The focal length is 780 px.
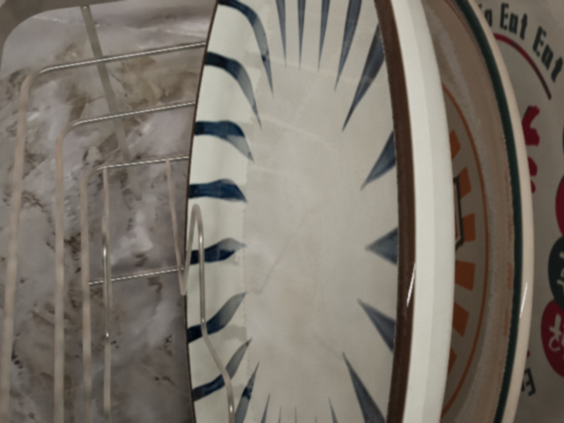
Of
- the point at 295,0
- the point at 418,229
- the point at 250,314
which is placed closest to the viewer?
the point at 418,229

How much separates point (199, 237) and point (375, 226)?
0.091 m

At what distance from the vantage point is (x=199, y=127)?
1.016ft

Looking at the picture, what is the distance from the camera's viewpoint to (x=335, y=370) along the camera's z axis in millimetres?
194

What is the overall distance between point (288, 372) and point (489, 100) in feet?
0.325

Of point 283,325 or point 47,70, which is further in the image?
point 47,70

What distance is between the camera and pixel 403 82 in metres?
0.134

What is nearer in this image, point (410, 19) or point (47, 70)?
point (410, 19)

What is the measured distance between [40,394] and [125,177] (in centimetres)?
11.6

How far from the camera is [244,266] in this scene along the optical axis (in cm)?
28.1

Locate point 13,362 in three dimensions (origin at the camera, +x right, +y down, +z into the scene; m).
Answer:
(-0.114, 0.064, 0.329)

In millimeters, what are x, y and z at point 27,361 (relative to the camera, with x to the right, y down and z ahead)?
(-108, 64, 329)

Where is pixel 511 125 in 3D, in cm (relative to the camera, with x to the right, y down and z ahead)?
(4.6, -1.7, 15.8)

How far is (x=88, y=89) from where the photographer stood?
42.7cm

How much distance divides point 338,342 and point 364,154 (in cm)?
4.7

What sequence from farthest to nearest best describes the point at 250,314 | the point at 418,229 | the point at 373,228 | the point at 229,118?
the point at 229,118 → the point at 250,314 → the point at 373,228 → the point at 418,229

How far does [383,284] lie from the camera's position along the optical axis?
0.549 feet

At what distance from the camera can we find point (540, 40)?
195 mm

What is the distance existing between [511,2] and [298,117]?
0.215 ft

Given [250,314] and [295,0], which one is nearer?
[295,0]

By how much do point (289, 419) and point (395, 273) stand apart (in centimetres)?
8.4

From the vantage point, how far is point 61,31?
0.460 meters

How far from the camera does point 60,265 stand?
11.54 inches
